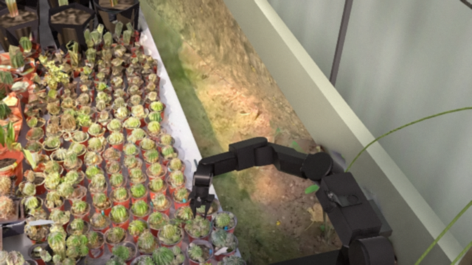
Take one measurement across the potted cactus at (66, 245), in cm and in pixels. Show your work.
Physical span ≈ 16.9 cm
Opposite edges: (47, 245), (87, 245)
Span in pixels = 87 − 47 = 40 px
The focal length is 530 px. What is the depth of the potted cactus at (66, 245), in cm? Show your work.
Distance = focal length × physical span ÷ span in pixels = 530 × 16.9 ÷ 40 = 223.9 cm
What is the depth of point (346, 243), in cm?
181.7
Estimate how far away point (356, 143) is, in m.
3.07
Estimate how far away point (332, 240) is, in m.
2.97
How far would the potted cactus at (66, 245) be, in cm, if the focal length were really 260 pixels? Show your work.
Distance = focal length × physical span ÷ span in pixels = 260 × 16.9 ÷ 40 = 109.8 cm
